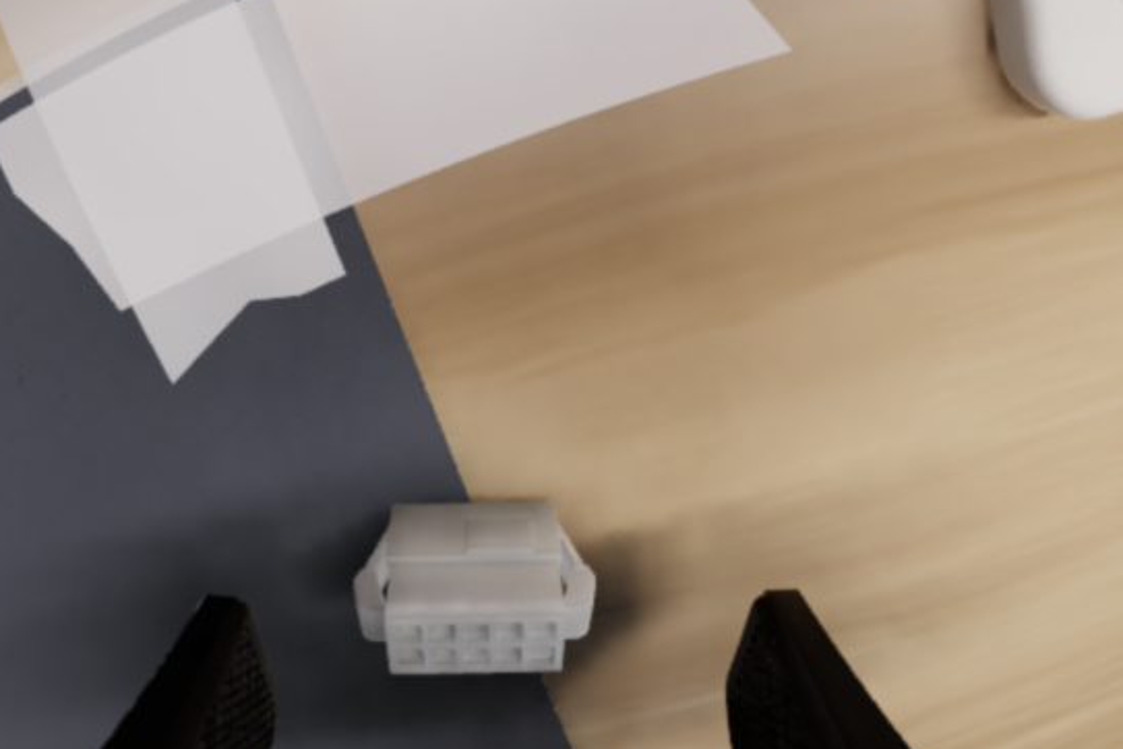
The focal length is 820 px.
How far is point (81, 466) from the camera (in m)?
0.117
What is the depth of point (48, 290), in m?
0.103
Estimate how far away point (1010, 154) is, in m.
0.092
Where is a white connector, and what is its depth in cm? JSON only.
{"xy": [509, 619], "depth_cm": 9.9}
